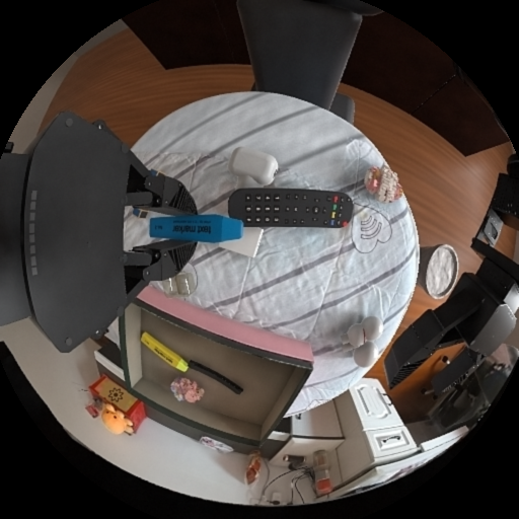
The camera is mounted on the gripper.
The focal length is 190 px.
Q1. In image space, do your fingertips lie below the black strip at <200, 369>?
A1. No.

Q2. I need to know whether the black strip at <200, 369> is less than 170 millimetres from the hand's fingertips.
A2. No

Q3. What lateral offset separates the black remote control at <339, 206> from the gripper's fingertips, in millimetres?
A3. 161 millimetres to the right.

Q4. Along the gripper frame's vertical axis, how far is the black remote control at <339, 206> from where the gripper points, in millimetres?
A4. It's 27 millimetres up in the gripper's frame.

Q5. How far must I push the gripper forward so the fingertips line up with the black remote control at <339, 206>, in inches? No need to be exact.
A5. Roughly 2 inches.

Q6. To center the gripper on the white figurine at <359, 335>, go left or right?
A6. That's right.

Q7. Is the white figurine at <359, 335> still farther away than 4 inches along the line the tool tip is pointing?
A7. No

